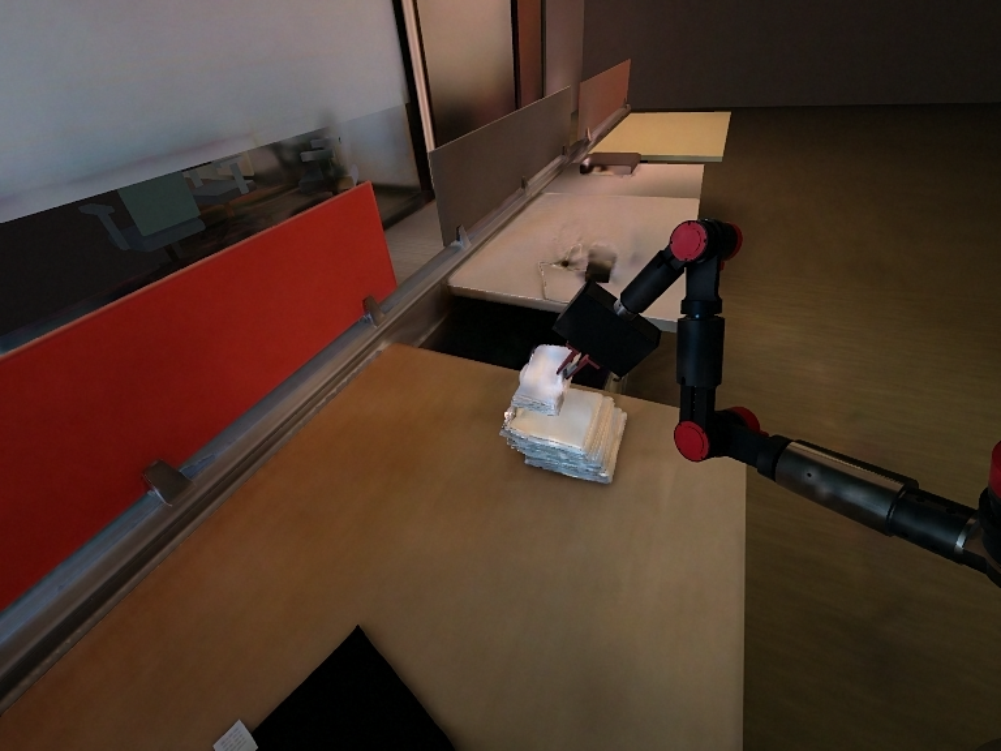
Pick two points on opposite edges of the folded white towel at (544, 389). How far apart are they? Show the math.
Physical size ≈ 8.8 cm
Edge pixels: (520, 380), (564, 397)
Size in the image = √((564 - 520)² + (397 - 380)²) = 47 px
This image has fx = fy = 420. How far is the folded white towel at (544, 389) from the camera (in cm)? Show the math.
Depth = focal length × physical size / size in the image = 420 × 8.8 / 47 = 78.6 cm
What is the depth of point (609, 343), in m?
0.649
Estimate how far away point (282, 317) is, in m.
0.932
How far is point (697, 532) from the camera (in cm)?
69.9
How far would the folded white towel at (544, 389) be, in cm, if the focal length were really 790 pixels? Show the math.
Depth = focal length × physical size / size in the image = 790 × 8.8 / 47 = 147.9 cm
